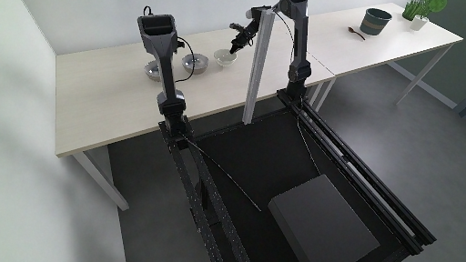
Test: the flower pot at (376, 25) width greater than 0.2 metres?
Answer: no
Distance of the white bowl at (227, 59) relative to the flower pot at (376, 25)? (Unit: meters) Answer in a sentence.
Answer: They're about 1.20 metres apart.
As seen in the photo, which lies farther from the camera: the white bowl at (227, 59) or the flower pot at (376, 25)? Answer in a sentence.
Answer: The flower pot is further away.
